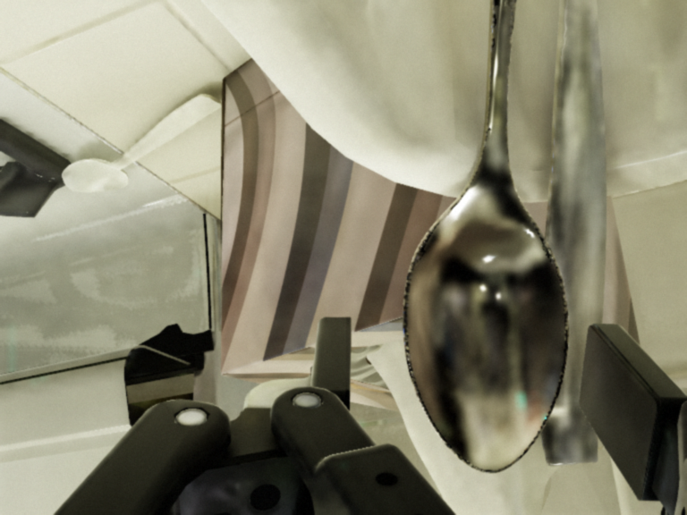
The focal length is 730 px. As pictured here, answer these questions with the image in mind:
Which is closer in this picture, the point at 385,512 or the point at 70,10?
the point at 385,512

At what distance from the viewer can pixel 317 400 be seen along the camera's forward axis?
119 millimetres

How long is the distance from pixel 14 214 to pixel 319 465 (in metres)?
0.330

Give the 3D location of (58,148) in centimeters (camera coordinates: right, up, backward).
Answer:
(-14.9, 5.7, -38.1)

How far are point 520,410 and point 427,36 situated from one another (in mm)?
89

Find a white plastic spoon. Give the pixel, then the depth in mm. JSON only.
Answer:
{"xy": [185, 115], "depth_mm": 319}

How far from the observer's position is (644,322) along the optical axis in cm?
39.0

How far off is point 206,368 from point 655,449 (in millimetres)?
302

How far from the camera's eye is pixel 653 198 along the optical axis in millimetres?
412

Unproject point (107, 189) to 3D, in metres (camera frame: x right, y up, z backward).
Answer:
(-0.129, 0.037, -0.396)

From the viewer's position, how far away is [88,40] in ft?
0.929

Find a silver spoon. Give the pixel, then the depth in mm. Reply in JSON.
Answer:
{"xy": [488, 385], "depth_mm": 175}

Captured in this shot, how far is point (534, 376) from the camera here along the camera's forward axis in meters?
0.173

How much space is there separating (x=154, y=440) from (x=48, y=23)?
0.218m

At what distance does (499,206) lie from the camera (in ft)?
0.546

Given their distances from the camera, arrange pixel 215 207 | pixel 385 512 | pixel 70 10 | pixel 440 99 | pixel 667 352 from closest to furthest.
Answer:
pixel 385 512 → pixel 440 99 → pixel 70 10 → pixel 667 352 → pixel 215 207

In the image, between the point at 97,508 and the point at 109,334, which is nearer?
the point at 97,508

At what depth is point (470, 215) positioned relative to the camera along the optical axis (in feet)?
0.548

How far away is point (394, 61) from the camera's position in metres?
0.146
